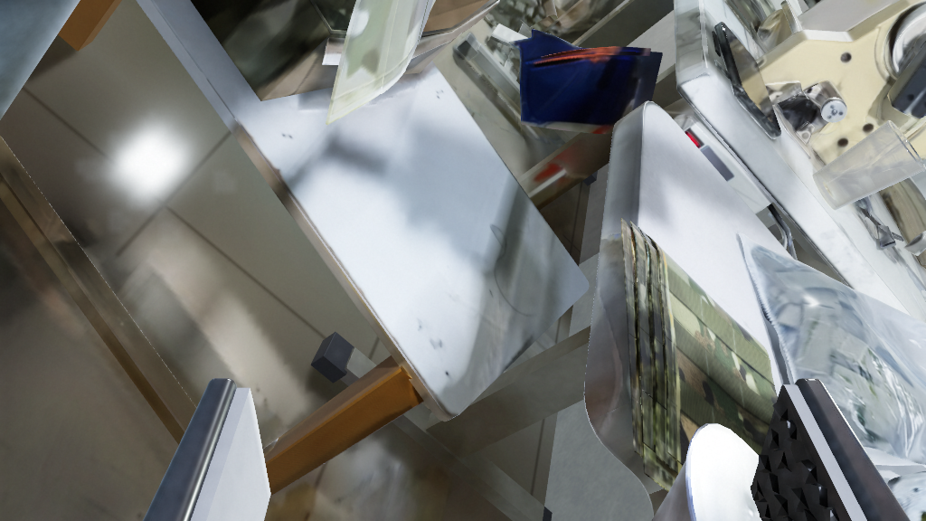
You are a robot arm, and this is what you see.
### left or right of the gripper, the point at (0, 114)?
left

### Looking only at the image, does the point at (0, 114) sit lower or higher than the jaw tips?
higher

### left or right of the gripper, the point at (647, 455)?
right

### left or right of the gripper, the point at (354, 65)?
left

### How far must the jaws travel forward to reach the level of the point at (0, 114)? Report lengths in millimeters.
approx. 229 mm

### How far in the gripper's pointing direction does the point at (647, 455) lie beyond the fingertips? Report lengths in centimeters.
approx. 20.4 cm

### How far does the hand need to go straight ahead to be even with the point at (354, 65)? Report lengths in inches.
approx. 5.9 in

